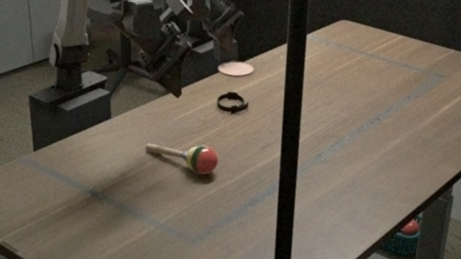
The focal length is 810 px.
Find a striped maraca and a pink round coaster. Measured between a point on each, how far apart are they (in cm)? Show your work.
Striped maraca: pixel (207, 161), depth: about 164.6 cm
Pink round coaster: pixel (241, 70), depth: about 218.2 cm
Offset in the image plane: about 21.7 cm
Depth offset = 218.2 - 164.6 = 53.6 cm
Distance = sqrt(offset in the image plane^2 + depth offset^2) = sqrt(21.7^2 + 53.6^2) = 57.8 cm
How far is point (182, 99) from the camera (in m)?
2.007
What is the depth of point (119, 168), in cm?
168.6
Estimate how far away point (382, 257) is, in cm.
284.9
